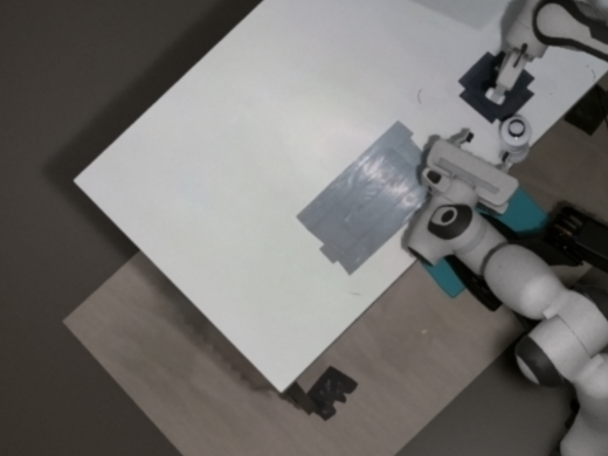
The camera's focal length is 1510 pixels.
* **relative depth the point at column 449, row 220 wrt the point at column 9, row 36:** -1.39 meters.
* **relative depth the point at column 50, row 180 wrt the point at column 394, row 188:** 0.91 meters.
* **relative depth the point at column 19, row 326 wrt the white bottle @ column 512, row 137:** 0.98 meters.
